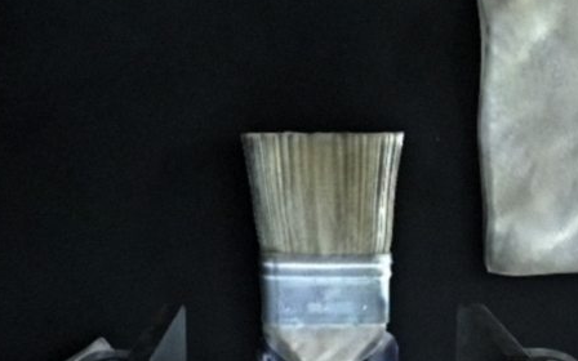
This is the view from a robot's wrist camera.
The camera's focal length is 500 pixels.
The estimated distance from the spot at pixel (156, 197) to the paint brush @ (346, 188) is 0.085 metres.
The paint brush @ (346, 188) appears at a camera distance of 0.207 metres.
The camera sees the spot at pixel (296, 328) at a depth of 0.218 metres.
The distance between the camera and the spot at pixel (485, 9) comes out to 0.203 metres.
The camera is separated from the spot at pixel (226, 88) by 0.217 metres.
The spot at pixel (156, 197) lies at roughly 0.223 metres from the camera.
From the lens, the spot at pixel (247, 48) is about 0.214 metres away.
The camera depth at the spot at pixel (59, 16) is 0.214 metres.
